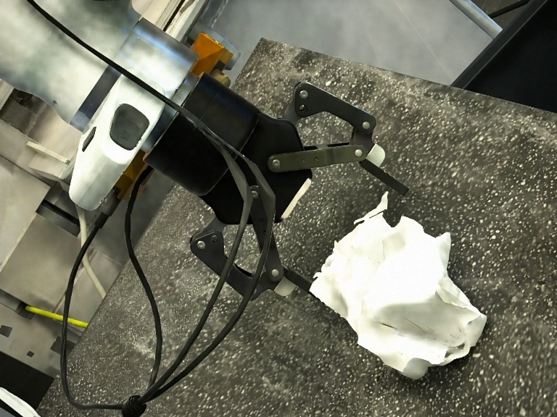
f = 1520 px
The white crumpled paper at (373, 289) lies at roughly 98.9 cm from the camera.
The distance from the camera to point (299, 373) is 111.7 cm.
From the lens, point (96, 58) is about 98.3 cm away.
